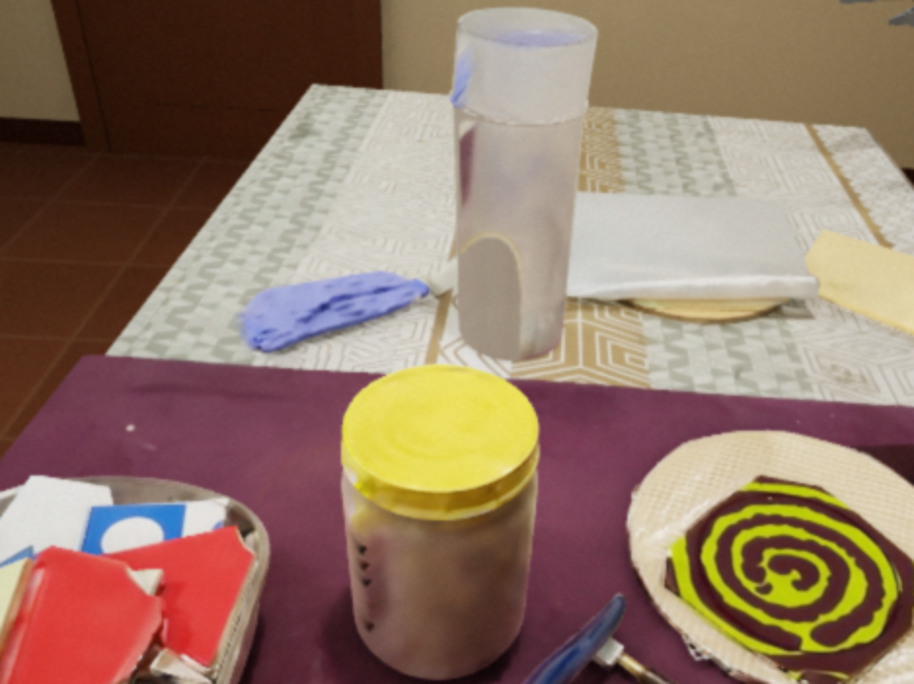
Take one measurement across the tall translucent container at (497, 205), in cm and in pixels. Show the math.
True size: about 8.3 cm
Edge pixels: (456, 231), (570, 238)
Size in pixels = sqrt((570 - 456)^2 + (238 - 231)^2) = 114 px
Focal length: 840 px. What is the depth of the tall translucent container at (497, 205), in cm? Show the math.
Depth = focal length * true size / size in pixels = 840 * 8.3 / 114 = 61.2 cm
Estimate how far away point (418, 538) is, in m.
0.36
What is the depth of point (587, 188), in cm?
92.2
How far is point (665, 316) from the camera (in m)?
0.71
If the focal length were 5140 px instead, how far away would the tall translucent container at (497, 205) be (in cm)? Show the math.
Depth = focal length * true size / size in pixels = 5140 * 8.3 / 114 = 374.2 cm
